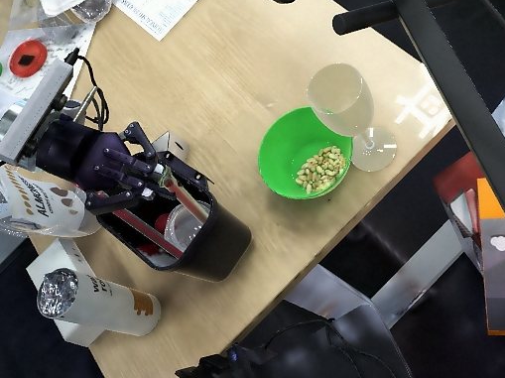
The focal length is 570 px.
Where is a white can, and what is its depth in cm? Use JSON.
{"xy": [139, 311], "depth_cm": 88.0}
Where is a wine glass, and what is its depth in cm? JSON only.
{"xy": [355, 112], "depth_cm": 74.4}
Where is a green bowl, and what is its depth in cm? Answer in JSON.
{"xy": [279, 149], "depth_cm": 94.9}
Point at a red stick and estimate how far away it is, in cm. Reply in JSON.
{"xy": [166, 173], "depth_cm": 69.2}
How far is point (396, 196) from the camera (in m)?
1.673
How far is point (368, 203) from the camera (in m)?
0.891
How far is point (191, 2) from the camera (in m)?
1.210
